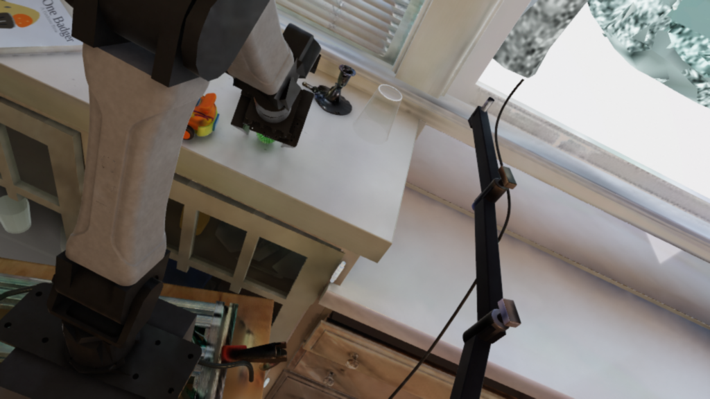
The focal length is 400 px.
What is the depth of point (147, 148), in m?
0.278
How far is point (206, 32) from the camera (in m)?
0.231
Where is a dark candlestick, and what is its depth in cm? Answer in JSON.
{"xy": [322, 93], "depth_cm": 91.3}
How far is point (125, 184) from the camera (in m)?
0.293
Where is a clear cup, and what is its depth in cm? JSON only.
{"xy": [384, 109], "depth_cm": 83.0}
